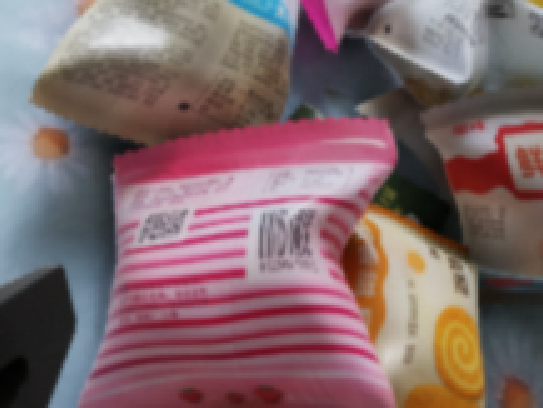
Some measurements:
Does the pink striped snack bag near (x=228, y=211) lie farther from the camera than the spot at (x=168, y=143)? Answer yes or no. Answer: no
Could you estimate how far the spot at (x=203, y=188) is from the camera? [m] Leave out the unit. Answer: 0.244
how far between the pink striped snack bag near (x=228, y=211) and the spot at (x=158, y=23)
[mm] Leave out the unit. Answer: 82
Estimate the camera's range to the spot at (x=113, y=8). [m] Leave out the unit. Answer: 0.250
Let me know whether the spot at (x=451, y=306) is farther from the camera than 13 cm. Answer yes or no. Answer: yes
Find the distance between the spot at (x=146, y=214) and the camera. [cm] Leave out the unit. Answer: 24.3
